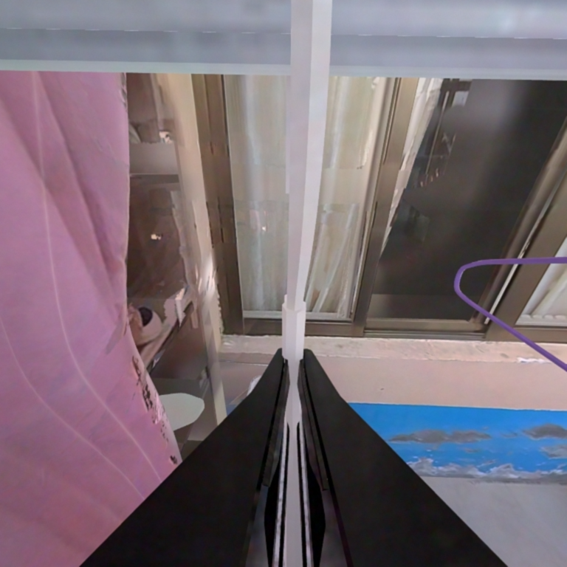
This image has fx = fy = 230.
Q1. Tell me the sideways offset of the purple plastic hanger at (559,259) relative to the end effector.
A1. right: 23.1 centimetres

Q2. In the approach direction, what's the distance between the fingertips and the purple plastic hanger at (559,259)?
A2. 12.6 centimetres

